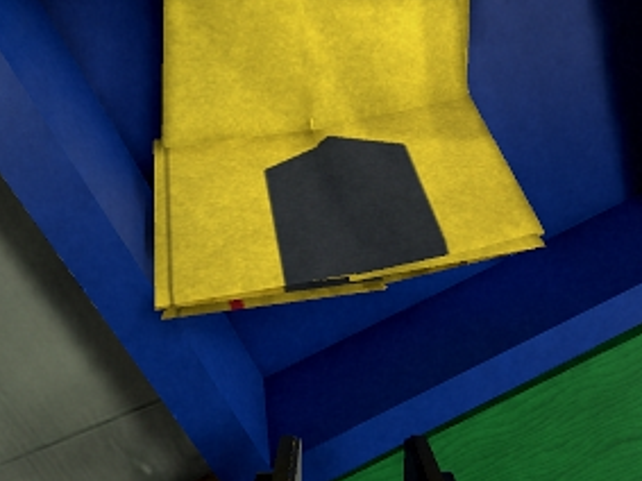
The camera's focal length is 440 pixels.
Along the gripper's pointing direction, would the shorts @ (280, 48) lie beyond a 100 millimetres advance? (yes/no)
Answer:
No
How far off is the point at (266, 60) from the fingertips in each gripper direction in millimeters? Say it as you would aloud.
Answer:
Left by thirty-seven millimetres, up by one hundred sixty-two millimetres, forward by fifty-seven millimetres
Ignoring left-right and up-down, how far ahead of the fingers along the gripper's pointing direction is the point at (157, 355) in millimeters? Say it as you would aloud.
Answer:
Nineteen millimetres
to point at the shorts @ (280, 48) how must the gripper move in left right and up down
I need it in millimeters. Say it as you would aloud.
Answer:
Left by thirty-one millimetres, up by one hundred sixty-seven millimetres
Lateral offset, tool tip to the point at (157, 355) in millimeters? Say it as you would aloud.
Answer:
Left by seventy-seven millimetres
